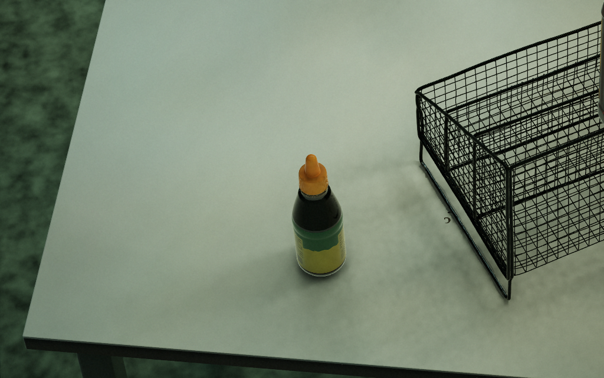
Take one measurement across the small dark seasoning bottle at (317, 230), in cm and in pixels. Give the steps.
Actual size: about 5.5 cm
Endpoints: (293, 233), (343, 228)
Apparent size = sqrt((343 - 293)^2 + (233 - 228)^2) = 50 px
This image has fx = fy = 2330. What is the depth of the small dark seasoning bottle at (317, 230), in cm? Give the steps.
Distance = focal length * actual size / apparent size = 2330 * 5.5 / 50 = 256.3 cm
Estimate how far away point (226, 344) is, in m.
2.531
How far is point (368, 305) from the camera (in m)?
2.549
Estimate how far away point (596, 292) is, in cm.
253.8
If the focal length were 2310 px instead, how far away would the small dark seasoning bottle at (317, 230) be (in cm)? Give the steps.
Distance = focal length * actual size / apparent size = 2310 * 5.5 / 50 = 254.1 cm
